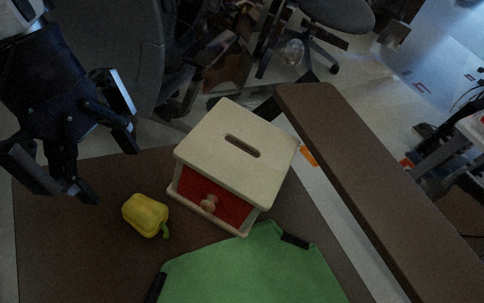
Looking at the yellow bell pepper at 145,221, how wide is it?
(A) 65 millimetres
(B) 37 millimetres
A
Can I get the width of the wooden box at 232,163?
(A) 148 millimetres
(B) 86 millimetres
A
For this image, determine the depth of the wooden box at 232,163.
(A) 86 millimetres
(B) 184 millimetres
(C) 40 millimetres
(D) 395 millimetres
D
